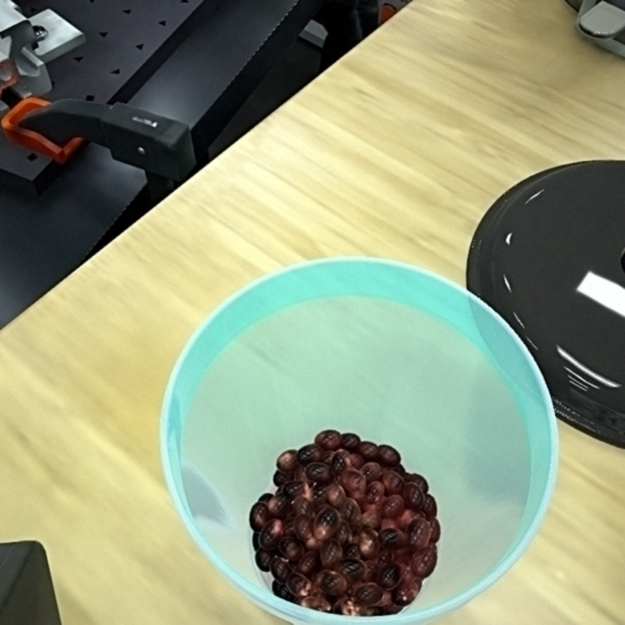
> Work out how the tool tip must move in its own frame to touch the red beans at pixel (272,538).
left 22 mm, down 67 mm, forward 69 mm
> Along the hand's up/down axis, how far is the spot at pixel (68,557) from the gripper's pointing line?
down 80 mm
> From the wrist camera, does the spot at pixel (224,28) show up left or right of the gripper?
left
